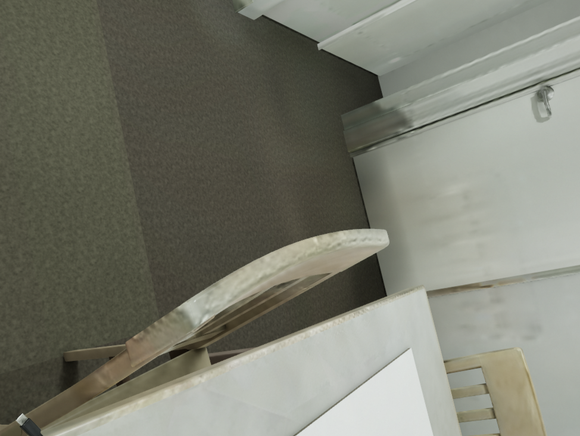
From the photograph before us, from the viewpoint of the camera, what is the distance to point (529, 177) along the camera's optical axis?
2297 millimetres

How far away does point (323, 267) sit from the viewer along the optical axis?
2.335 feet

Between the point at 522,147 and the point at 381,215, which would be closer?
the point at 522,147

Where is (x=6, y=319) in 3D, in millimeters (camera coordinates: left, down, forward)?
(640, 230, 1132)

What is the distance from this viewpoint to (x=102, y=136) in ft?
4.820

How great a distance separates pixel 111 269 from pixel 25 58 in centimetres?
60.3

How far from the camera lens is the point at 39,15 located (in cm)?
139.7

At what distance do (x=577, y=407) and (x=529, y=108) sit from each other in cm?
138.2

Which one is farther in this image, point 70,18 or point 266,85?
point 266,85

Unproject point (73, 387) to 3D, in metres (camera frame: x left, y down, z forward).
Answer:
(0.228, 0.178, 0.529)

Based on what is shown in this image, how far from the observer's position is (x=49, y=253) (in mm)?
1252

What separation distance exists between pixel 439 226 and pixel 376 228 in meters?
0.345

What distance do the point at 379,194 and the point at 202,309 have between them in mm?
2369

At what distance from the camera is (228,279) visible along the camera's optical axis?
1.484ft

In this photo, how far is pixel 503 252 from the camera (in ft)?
7.779

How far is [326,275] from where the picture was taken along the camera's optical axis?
0.791 metres

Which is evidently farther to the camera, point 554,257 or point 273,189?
point 554,257
